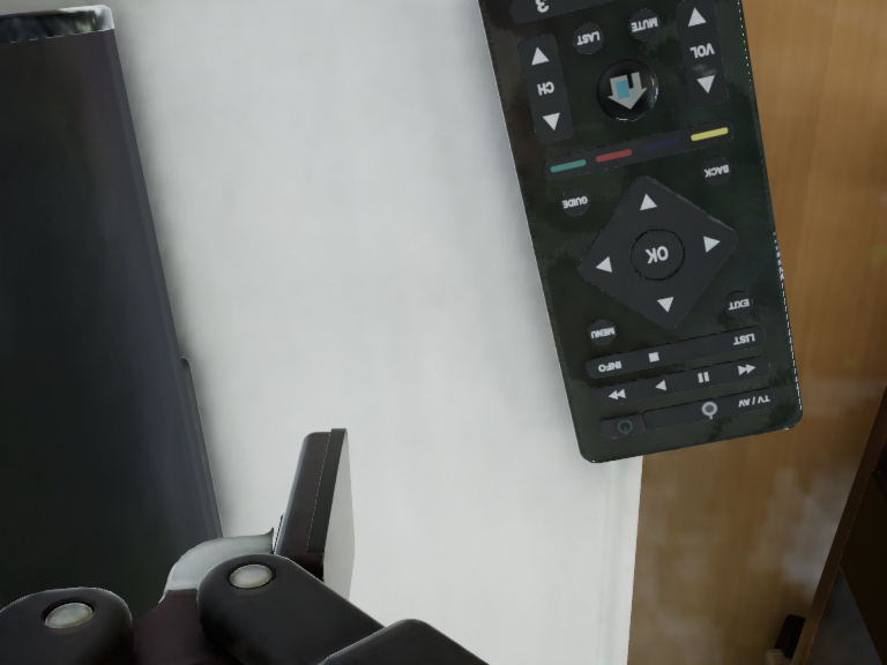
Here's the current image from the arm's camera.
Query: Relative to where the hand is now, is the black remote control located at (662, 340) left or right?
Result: right
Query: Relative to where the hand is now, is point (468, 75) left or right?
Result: left
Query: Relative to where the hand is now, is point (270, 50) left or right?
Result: left
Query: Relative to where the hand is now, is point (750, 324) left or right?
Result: right
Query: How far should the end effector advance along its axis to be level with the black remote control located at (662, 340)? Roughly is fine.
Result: 8 cm
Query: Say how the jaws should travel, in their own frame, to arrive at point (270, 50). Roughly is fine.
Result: 7 cm left; 5 cm up; 11 cm forward
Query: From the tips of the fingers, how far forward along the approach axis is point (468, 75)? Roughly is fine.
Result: 11 cm
